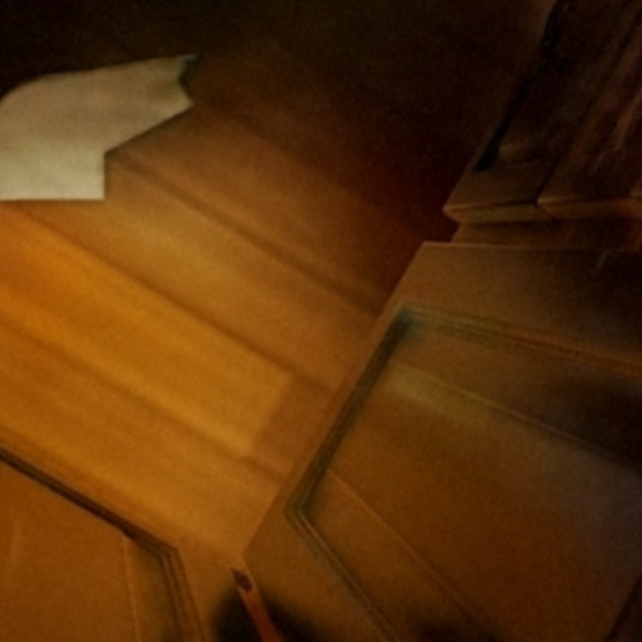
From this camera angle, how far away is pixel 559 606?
0.612 metres

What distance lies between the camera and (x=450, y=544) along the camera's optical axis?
76.5 centimetres

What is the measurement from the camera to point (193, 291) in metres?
1.281

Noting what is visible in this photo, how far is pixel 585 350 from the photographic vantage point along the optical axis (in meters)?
0.737

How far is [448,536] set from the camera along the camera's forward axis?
774 mm

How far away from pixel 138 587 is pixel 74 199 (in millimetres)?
445

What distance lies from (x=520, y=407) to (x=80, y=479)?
58.4 centimetres

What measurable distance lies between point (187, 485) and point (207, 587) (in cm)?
26.9

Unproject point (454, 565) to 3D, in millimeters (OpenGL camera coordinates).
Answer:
(65, -118, -744)

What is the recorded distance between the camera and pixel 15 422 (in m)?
1.263

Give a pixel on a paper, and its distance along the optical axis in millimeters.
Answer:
(48, 152), 1251 millimeters

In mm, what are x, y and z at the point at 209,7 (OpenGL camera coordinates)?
(-97, 273, -1269)

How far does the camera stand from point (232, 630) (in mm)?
928

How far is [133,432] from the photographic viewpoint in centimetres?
128.0
